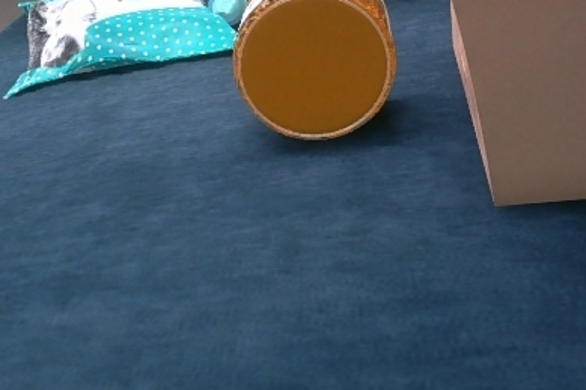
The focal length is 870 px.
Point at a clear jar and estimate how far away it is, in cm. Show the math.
Pixel: (294, 45)
Edge pixels: (233, 51), (394, 51)
Apparent size = 394 − 233 = 161 px
Real size ≈ 7.8 cm
Depth = focal length × real size ÷ apparent size = 870 × 7.8 ÷ 161 = 42.1 cm
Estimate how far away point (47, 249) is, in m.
0.390
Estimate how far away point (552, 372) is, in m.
0.254
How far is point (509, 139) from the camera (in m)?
0.337
